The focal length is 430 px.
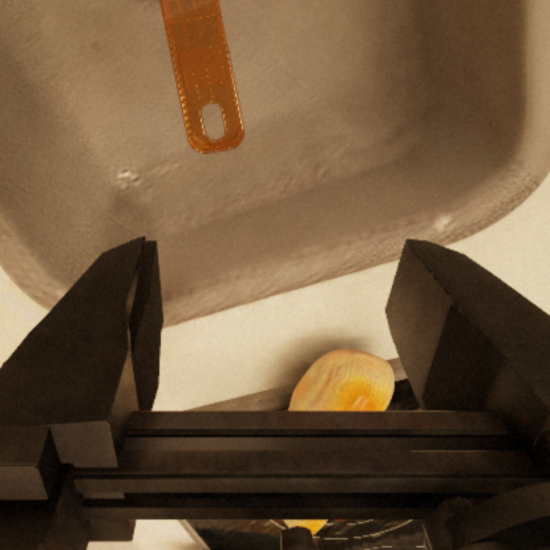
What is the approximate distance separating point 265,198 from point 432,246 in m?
0.111

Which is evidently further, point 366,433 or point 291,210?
point 291,210

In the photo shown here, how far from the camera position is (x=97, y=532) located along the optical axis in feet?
0.210

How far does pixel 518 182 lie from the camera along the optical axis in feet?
0.448

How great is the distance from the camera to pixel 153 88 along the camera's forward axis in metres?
0.169

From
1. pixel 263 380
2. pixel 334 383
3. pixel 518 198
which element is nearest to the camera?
pixel 518 198

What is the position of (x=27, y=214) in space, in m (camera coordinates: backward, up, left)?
(-0.136, 0.021, 0.084)

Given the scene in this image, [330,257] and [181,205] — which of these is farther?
[181,205]

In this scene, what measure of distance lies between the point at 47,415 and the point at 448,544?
0.047 meters

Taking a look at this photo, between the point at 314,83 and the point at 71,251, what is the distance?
119 mm

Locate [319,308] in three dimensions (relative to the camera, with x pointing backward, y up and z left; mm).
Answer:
(-165, -12, -15)

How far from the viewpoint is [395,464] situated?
0.060 metres

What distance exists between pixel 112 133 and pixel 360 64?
109 millimetres

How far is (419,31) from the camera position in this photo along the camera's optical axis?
16.0 centimetres

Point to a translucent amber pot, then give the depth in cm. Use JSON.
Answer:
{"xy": [194, 73], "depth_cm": 14.5}

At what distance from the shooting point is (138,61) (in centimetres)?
16.3

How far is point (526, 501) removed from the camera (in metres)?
0.049

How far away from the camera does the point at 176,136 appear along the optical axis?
18.2 centimetres
